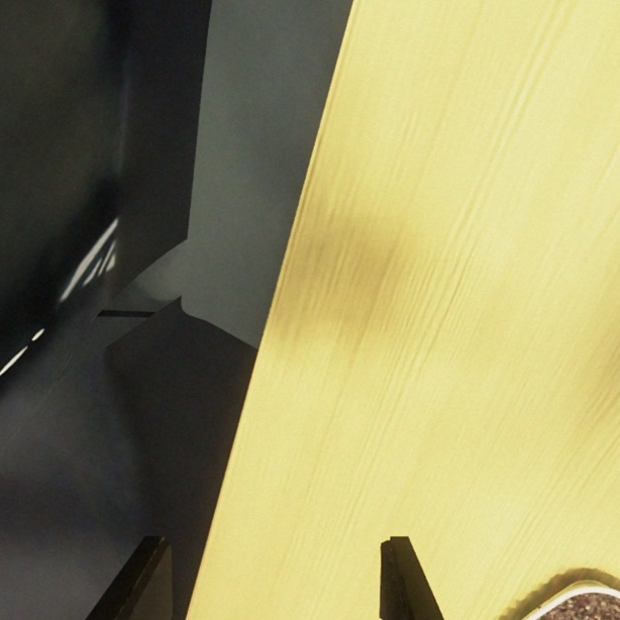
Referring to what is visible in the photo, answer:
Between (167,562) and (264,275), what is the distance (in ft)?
3.345

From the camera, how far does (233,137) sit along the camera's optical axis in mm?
1081

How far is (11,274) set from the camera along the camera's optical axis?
0.630 meters

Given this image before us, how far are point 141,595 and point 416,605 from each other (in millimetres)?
77

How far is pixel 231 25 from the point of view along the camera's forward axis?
1007 millimetres

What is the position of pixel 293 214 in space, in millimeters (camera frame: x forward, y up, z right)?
(1110, 210, -37)

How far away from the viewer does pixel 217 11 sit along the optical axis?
1004mm

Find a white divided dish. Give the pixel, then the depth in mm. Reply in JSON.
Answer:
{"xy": [534, 614], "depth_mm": 403}

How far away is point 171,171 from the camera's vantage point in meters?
1.012

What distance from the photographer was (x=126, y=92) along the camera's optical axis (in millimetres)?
792

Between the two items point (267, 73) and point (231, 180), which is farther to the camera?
point (231, 180)

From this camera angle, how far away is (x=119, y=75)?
763mm

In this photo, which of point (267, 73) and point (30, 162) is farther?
point (267, 73)

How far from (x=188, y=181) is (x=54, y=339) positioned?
0.496 meters

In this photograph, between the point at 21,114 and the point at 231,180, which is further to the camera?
the point at 231,180

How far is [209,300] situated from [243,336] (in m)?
0.121

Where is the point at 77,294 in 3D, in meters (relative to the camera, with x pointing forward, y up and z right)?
(0.790, 0.025, -0.362)

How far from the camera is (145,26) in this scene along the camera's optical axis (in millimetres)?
802
